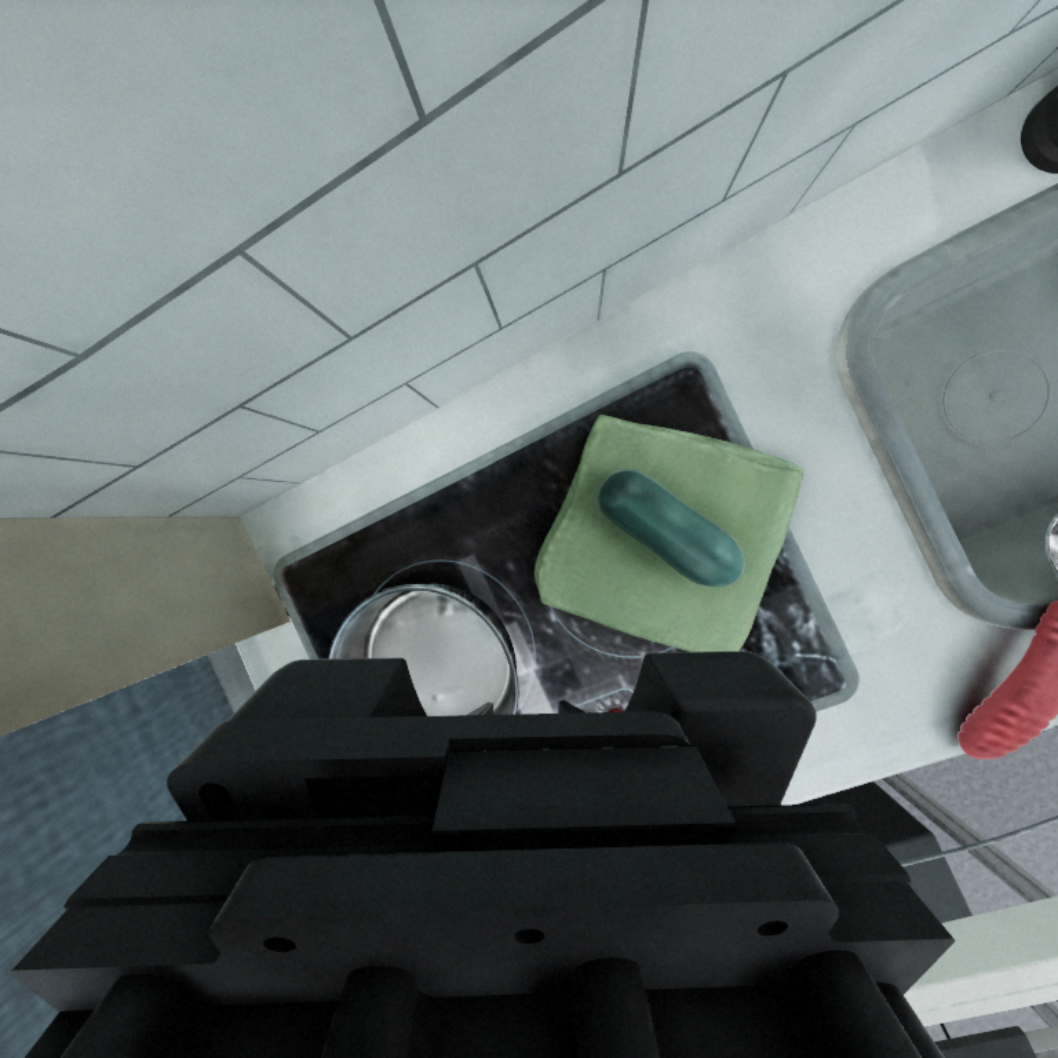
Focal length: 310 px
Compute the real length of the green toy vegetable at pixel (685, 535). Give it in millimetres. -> Probably 69 mm.
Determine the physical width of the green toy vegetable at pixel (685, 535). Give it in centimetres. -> I'd estimate 2.5 cm.
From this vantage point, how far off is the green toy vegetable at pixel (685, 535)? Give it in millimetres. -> 131 mm or so.
